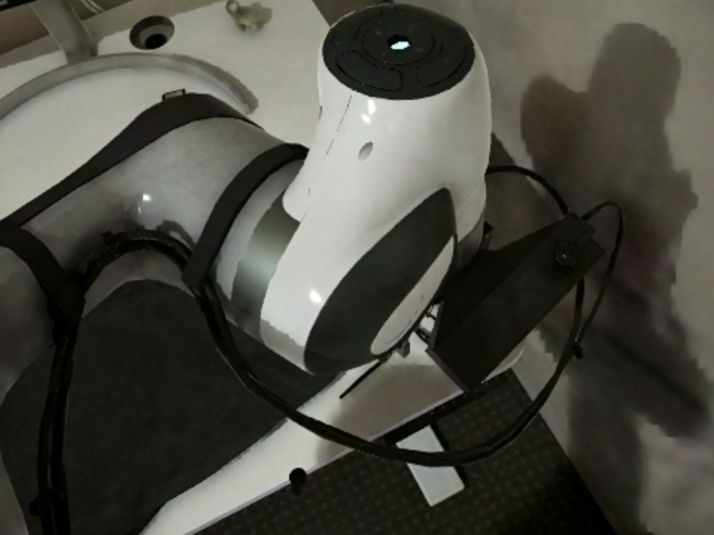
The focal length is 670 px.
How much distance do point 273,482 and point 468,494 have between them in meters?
0.96

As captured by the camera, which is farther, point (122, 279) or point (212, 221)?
point (122, 279)

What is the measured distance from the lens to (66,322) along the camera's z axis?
297 mm

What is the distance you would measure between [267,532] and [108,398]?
0.95 meters

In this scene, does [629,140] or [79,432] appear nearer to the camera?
[79,432]

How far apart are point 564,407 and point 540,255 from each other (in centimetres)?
103.4

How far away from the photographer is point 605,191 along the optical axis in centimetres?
82.5

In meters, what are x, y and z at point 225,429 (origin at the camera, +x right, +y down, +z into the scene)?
(-0.130, 0.161, 0.669)

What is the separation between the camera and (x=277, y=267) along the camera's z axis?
0.30 metres

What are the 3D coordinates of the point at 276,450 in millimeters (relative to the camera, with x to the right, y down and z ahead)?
(-81, 184, 676)

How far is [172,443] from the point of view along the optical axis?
2.194 ft

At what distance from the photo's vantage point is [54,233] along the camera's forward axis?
29.5cm

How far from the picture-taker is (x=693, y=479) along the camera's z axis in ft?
3.16

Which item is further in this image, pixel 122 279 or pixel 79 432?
pixel 79 432

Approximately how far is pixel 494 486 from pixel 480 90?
1360 millimetres

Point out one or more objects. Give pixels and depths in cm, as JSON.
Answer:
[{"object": "monitor", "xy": [52, 14], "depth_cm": 87.7}, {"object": "little toy", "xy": [233, 11], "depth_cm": 90.9}]

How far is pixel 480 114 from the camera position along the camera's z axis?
31.8 cm

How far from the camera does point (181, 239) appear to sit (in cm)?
32.3
